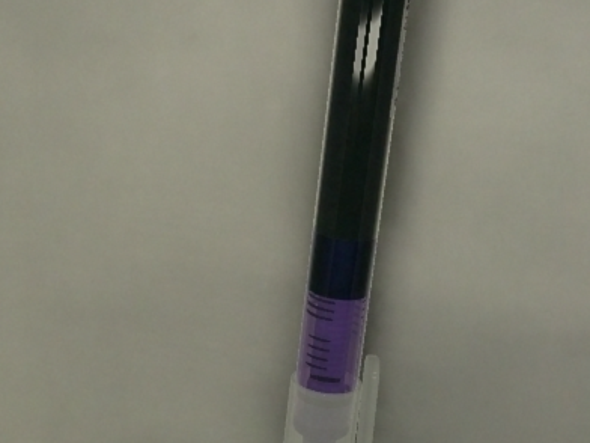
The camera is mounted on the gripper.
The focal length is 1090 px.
Looking through the camera, the spot at 539,74 is about 17 centimeters away.
Measured point to point, the spot at 92,407 and the spot at 54,127 are 5 centimeters apart.
From where the picture was taken, the spot at 54,127 is about 17 centimeters away.
The range from the camera to the spot at 220,332 is 18 centimeters.
The spot at 464,82 appears at a camera distance of 17 centimeters.
The estimated depth of the spot at 241,178 from the camera is 18 centimeters.
